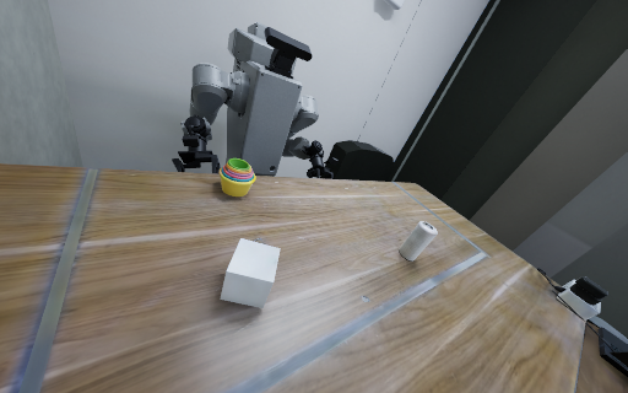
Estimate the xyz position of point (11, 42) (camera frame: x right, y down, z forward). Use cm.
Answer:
(-85.7, -43.6, 61.0)

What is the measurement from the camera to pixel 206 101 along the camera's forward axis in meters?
0.831

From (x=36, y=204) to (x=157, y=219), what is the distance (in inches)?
6.45

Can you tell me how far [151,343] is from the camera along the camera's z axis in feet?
0.828

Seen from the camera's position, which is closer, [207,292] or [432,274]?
[207,292]

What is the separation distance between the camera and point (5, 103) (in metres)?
0.581

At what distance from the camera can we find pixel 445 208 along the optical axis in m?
1.017

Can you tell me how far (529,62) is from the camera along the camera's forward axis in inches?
63.88

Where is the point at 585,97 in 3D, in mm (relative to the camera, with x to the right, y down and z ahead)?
(1757, -639, 1392)

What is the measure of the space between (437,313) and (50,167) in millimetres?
815

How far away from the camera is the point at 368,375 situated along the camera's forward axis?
0.306 m

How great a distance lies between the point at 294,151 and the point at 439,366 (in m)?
0.968

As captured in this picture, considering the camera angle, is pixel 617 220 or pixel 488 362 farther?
pixel 617 220

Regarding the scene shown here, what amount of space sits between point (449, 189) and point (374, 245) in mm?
1913

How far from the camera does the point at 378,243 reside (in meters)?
0.582

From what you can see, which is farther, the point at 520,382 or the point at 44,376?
the point at 520,382

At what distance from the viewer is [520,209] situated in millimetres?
1649
